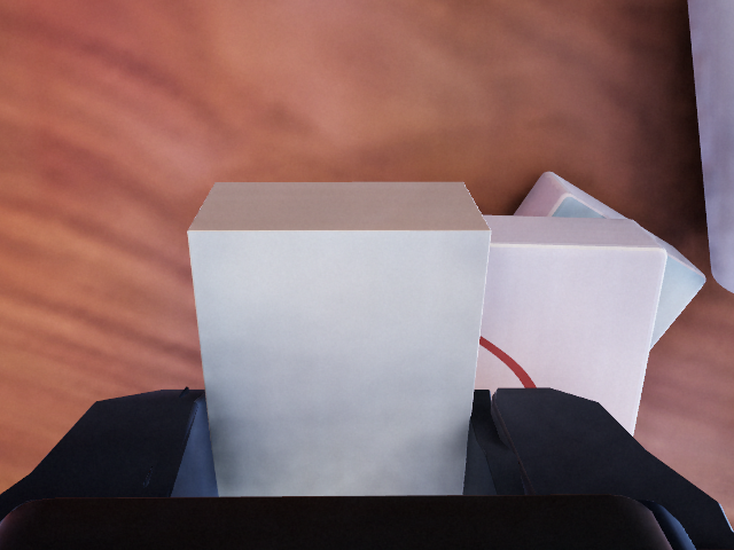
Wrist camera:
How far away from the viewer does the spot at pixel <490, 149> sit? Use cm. ~14.2 cm.
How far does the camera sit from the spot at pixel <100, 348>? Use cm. ~15.4 cm.
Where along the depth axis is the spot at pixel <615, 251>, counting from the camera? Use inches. ~4.7 in.
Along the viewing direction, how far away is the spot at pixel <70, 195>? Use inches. ~5.6 in.
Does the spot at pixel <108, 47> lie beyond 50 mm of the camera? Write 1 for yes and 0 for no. 1
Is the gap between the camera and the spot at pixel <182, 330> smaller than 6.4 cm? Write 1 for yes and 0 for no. 0
